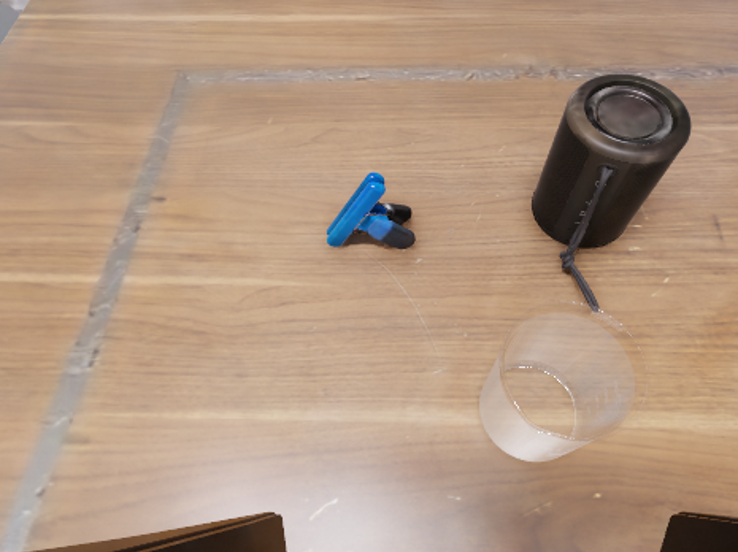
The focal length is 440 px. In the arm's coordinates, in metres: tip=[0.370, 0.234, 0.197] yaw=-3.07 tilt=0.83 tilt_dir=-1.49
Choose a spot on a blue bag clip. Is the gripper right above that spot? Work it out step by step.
Blue bag clip: at (380, 219)
Where the gripper would land: (431, 528)
Offset right in the image ≈ -0.034 m
Offset up in the image ≈ 0.213 m
Image right, in the arm's axes = (cos(yaw), sin(yaw)) = (cos(-3.07), sin(-3.07)) = (-0.997, -0.072)
Image up, in the arm's axes = (-sin(yaw), cos(yaw)) = (0.072, -0.997)
Move = offset right · image right + offset up · image up = -0.034 · (-0.997, -0.072) + 0.213 · (0.072, -0.997) = (0.049, -0.210) m
Target = tip + move = (0.370, 0.234) + (0.049, -0.210) = (0.419, 0.024) m
Distance to move = √(0.049² + (-0.210)²) = 0.216 m
Lined up (within 0.02 m)? 0.216 ≥ 0.02, so no
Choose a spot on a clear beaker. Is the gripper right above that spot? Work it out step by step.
Clear beaker: at (564, 349)
Where the gripper would land: (431, 528)
Offset right in the image ≈ 0.087 m
Offset up in the image ≈ 0.102 m
Image right, in the arm's axes = (cos(yaw), sin(yaw)) = (cos(-3.07), sin(-3.07)) = (-0.997, -0.072)
Image up, in the arm's axes = (-sin(yaw), cos(yaw)) = (0.072, -0.997)
Move = offset right · image right + offset up · image up = 0.087 · (-0.997, -0.072) + 0.102 · (0.072, -0.997) = (-0.079, -0.108) m
Target = tip + move = (0.370, 0.234) + (-0.079, -0.108) = (0.291, 0.126) m
Distance to move = √((-0.079)² + (-0.108)²) = 0.134 m
Lined up (within 0.02 m)? 0.134 ≥ 0.02, so no
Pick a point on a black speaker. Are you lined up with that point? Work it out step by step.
Black speaker: at (618, 149)
Where the gripper would land: (431, 528)
Offset right in the image ≈ 0.118 m
Offset up in the image ≈ 0.211 m
Image right, in the arm's axes = (cos(yaw), sin(yaw)) = (cos(-3.07), sin(-3.07)) = (-0.997, -0.072)
Image up, in the arm's axes = (-sin(yaw), cos(yaw)) = (0.072, -0.997)
Move = offset right · image right + offset up · image up = 0.118 · (-0.997, -0.072) + 0.211 · (0.072, -0.997) = (-0.102, -0.219) m
Target = tip + move = (0.370, 0.234) + (-0.102, -0.219) = (0.268, 0.015) m
Distance to move = √((-0.102)² + (-0.219)²) = 0.242 m
Lined up (within 0.02 m)? 0.242 ≥ 0.02, so no
